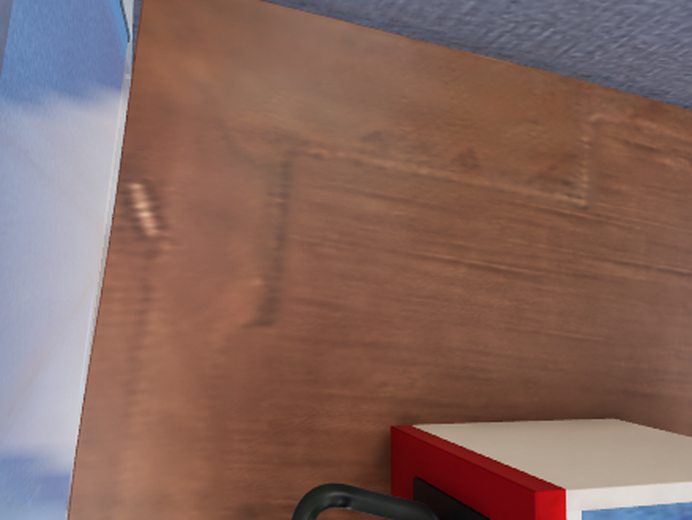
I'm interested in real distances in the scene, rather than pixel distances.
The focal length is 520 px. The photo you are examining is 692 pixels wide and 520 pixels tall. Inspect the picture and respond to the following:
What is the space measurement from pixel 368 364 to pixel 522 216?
0.110m

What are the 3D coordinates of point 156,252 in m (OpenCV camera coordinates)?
(-0.077, -0.003, 0.202)

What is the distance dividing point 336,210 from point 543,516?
135 millimetres

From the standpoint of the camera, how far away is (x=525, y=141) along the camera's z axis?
0.923ft

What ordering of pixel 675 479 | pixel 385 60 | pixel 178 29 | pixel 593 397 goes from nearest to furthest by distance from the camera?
pixel 675 479 < pixel 178 29 < pixel 385 60 < pixel 593 397

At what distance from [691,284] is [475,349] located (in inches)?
5.53

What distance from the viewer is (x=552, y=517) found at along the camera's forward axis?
161mm

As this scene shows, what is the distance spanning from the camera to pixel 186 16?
21.5 centimetres

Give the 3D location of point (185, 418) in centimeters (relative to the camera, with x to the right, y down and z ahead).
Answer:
(-6.5, 6.3, 20.2)

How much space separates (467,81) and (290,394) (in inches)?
6.86

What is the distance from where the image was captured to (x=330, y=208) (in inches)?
9.24

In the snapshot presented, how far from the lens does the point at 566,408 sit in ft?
0.908

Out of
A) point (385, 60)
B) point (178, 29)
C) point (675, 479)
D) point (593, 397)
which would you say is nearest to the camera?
point (675, 479)

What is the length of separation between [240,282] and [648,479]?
15.3 cm

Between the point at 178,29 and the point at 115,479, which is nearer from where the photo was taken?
the point at 115,479

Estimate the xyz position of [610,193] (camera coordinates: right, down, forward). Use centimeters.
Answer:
(13.5, -3.6, 30.1)

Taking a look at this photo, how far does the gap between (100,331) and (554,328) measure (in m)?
0.214

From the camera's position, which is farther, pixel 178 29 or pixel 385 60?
pixel 385 60

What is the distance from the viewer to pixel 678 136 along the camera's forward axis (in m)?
0.324

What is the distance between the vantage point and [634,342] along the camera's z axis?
29.8 centimetres

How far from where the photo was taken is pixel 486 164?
0.887ft

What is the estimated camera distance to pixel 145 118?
0.671 ft
